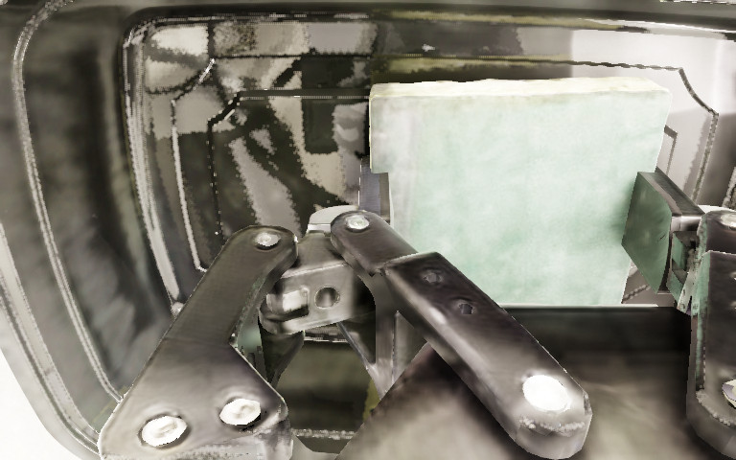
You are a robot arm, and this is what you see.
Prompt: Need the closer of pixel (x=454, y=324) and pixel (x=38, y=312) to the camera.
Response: Pixel (x=454, y=324).

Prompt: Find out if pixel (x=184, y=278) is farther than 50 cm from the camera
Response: Nope.

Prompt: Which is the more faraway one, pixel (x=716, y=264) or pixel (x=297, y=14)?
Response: Pixel (x=297, y=14).

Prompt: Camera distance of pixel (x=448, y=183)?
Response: 14.8 cm.

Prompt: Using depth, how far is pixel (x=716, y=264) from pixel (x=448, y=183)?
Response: 6.7 cm.

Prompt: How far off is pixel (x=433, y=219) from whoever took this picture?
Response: 15.4 cm.

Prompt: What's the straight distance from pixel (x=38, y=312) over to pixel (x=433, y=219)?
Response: 10.5 cm.

